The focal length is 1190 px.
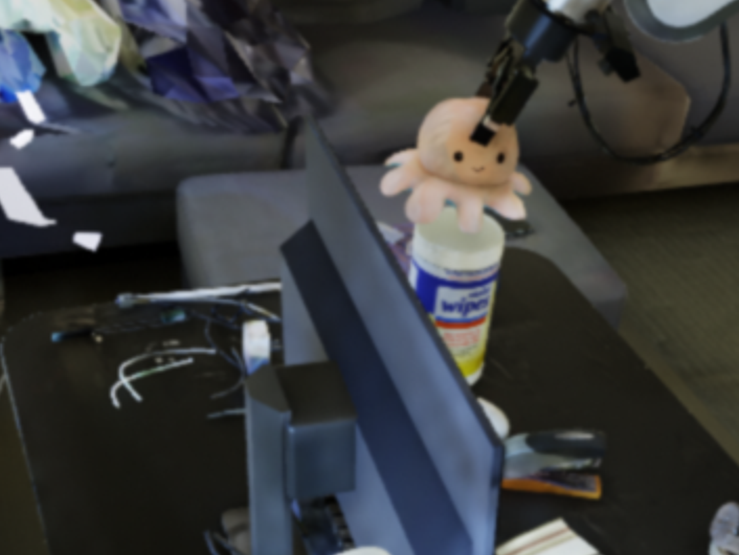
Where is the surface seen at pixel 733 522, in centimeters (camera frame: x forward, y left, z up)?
(124.2, -38.8, -26.1)

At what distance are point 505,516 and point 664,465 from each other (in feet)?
0.74

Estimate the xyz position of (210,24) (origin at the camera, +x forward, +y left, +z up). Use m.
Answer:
(2.831, 0.369, 0.589)

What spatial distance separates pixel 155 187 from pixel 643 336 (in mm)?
1223

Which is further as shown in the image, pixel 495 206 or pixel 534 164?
pixel 534 164

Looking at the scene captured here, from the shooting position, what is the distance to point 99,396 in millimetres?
1443

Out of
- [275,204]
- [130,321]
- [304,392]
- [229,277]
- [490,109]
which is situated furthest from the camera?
[275,204]

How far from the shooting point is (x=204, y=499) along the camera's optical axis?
1308 millimetres

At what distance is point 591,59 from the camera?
10.388 ft

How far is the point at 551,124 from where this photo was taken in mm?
2958

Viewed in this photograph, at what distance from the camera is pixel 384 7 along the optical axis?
10.700ft

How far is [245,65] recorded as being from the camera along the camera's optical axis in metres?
2.81

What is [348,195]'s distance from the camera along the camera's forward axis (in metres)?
1.10

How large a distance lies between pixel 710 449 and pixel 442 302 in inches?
14.92

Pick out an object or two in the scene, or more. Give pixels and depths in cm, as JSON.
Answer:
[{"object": "striped card", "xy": [562, 553], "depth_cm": 126.7}, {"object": "black computer monitor", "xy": [402, 476], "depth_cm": 96.2}]

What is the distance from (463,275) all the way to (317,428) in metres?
0.42

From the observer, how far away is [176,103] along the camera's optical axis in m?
2.69

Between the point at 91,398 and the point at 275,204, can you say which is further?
the point at 275,204
